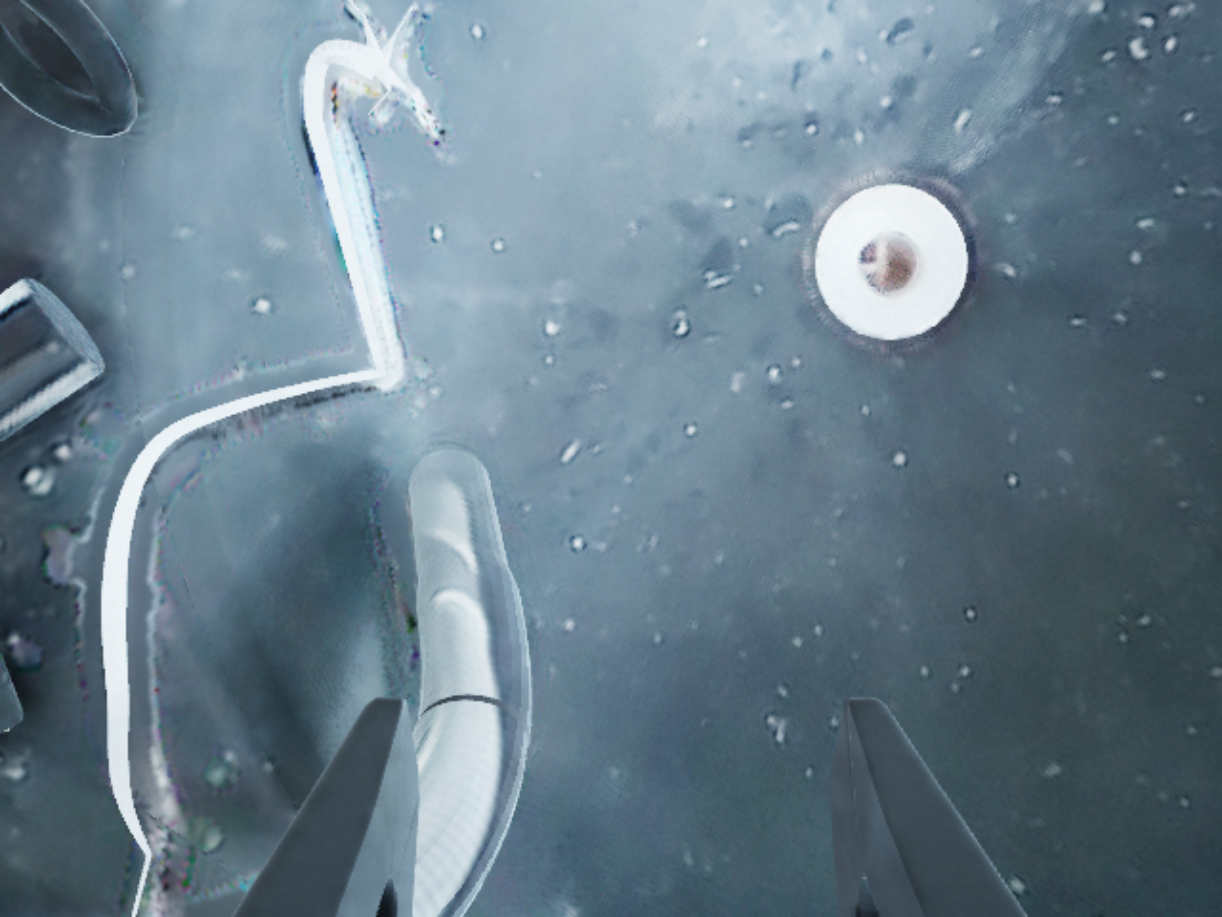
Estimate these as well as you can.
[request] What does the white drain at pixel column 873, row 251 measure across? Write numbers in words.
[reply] Fifty-nine millimetres.
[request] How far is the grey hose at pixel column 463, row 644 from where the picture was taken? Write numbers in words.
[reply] Two hundred ninety-seven millimetres.
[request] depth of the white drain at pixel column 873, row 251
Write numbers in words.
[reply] Five hundred twelve millimetres.
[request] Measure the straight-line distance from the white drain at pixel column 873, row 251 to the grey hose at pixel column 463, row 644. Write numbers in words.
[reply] Two hundred eighty-three millimetres.
